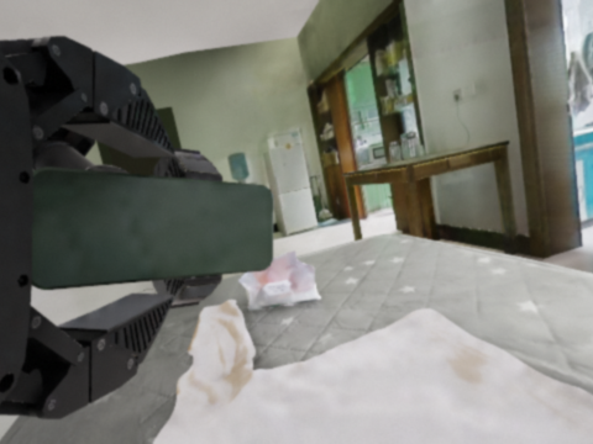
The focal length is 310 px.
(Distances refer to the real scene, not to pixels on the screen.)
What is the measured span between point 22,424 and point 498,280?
22.90 inches

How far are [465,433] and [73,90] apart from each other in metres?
0.286

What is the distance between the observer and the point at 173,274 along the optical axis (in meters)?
0.196

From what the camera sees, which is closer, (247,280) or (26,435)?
(26,435)

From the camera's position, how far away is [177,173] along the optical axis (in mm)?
219

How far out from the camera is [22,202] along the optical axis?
2.61 inches

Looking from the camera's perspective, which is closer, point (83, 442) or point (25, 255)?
point (25, 255)

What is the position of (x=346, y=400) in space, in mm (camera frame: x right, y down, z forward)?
(39, 146, 262)

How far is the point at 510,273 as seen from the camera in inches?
18.19

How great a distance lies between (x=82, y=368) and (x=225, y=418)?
0.593ft

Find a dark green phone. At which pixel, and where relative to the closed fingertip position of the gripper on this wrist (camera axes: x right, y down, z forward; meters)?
(180,236), offset (0.013, 0.007, -0.001)

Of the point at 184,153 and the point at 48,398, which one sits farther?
the point at 184,153

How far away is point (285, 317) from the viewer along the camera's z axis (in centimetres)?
43.9

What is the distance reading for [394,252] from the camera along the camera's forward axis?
64.8 cm

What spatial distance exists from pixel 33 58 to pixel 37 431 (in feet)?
1.200

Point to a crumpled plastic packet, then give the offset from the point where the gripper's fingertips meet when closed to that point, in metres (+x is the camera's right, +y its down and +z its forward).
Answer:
[294, 280], offset (0.084, 0.087, 0.277)

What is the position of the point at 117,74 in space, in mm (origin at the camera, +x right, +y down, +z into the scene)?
(-78, -64, 127)

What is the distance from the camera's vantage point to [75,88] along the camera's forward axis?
10.2 cm

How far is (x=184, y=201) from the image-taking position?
201mm
